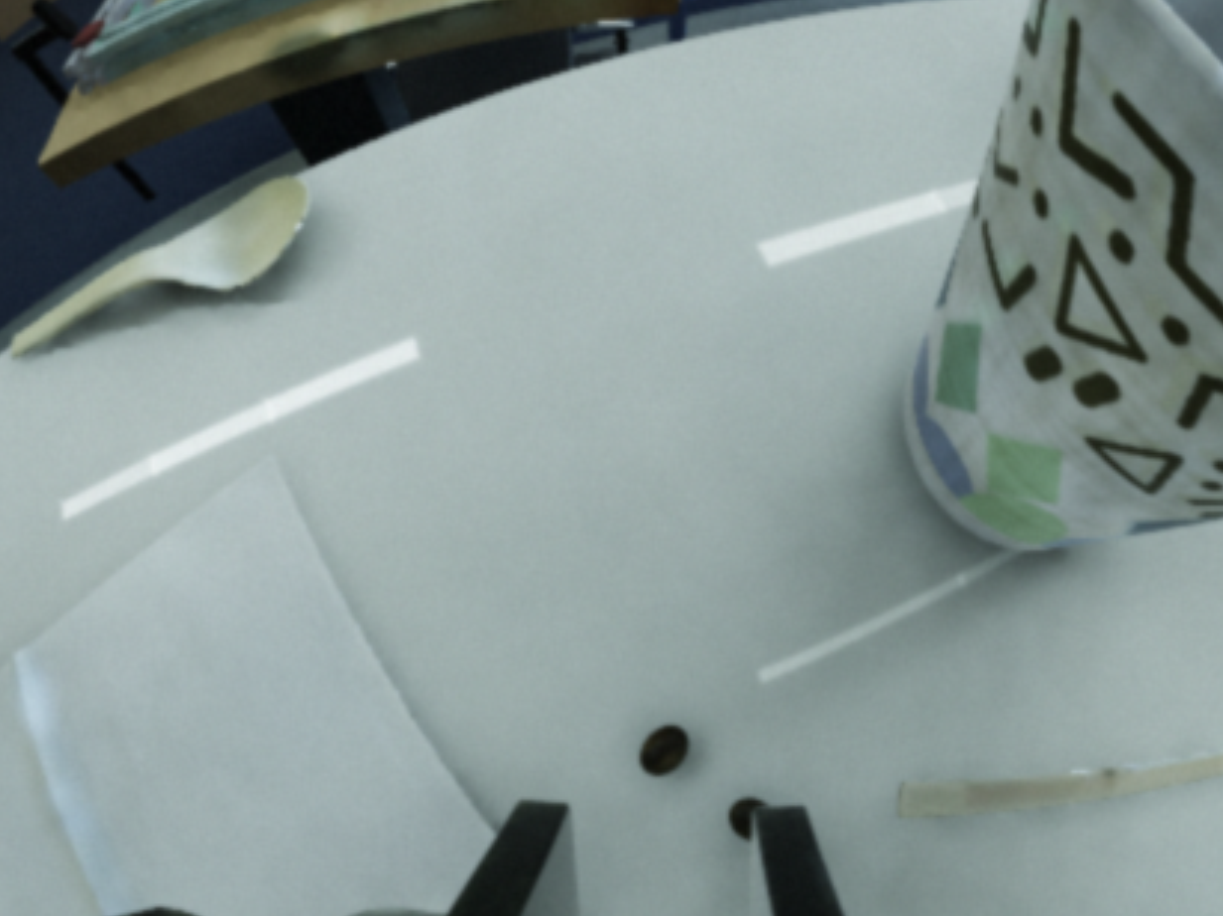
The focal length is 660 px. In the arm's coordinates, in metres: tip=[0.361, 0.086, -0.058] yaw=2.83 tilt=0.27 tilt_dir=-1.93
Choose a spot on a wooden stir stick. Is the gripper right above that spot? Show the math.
Wooden stir stick: pixel (1069, 789)
Where the gripper would land: (670, 804)
Error right in the image ≈ 0.084 m
Error up in the image ≈ -0.006 m (measured in the arm's xy plane; from this camera angle, the point appears above the landing spot)
Image right, in the arm's axes = (cos(yaw), sin(yaw)) = (cos(2.83), sin(2.83)) = (-0.952, 0.307)
Image up, in the arm's axes = (-sin(yaw), cos(yaw)) = (-0.307, -0.952)
Move = error right * image right + error up * image up = 0.084 * (-0.952, 0.307) + (-0.006) * (-0.307, -0.952) = (-0.078, 0.032) m
Goal = tip + move = (0.361, 0.086) + (-0.078, 0.032) = (0.283, 0.118) m
Distance to move = sqrt((-0.078)^2 + 0.032^2) = 0.084 m
Lined up (within 0.02 m)? 0.084 >= 0.02, so no
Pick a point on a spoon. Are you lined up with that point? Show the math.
Spoon: pixel (275, 206)
Where the gripper would land: (670, 804)
Error right in the image ≈ -0.118 m
Error up in the image ≈ 0.142 m
Image right, in the arm's axes = (cos(yaw), sin(yaw)) = (cos(2.83), sin(2.83)) = (-0.952, 0.307)
Image up, in the arm's axes = (-sin(yaw), cos(yaw)) = (-0.307, -0.952)
Move = error right * image right + error up * image up = -0.118 * (-0.952, 0.307) + 0.142 * (-0.307, -0.952) = (0.069, -0.171) m
Goal = tip + move = (0.361, 0.086) + (0.069, -0.171) = (0.430, -0.085) m
Distance to move = sqrt(0.069^2 + (-0.171)^2) = 0.184 m
Lined up (within 0.02 m)? 0.184 >= 0.02, so no
